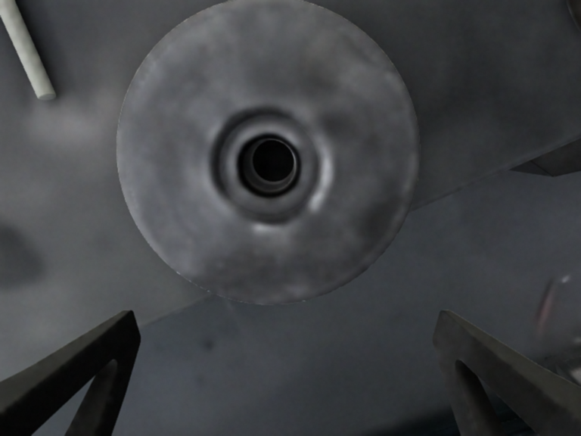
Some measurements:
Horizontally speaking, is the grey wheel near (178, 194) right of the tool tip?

Nope.

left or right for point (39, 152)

Left.

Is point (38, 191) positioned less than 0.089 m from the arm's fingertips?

Nope.

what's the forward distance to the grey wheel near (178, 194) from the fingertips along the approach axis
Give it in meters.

About 0.019 m.

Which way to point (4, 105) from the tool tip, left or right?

Left.

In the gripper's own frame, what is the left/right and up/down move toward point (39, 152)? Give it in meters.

0.109 m left / 0.040 m up.

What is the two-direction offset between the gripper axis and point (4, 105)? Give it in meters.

0.120 m left / 0.058 m up.

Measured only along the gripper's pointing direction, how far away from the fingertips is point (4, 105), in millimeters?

About 67 mm.

